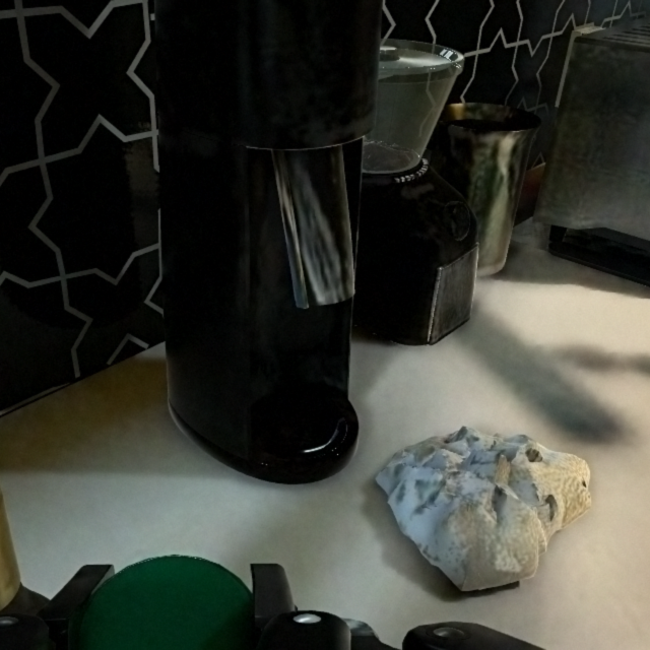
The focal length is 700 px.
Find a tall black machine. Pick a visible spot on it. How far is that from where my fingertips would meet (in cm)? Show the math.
Where the fingertips would meet: pixel (183, 616), depth: about 14.2 cm
Tall black machine: pixel (283, 253), depth: about 54.3 cm
Ahead = object depth - fingertip depth = 54.3 - 14.2 = 40.1 cm
Right of the fingertips: about 4.2 cm
Down from the fingertips: about -11.5 cm
Distance = sqrt(ahead^2 + right^2 + down^2) = sqrt(40.1^2 + 4.2^2 + (-11.5)^2) = 41.9 cm
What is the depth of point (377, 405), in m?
0.633
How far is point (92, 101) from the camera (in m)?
0.559
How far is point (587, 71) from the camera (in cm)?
80.7
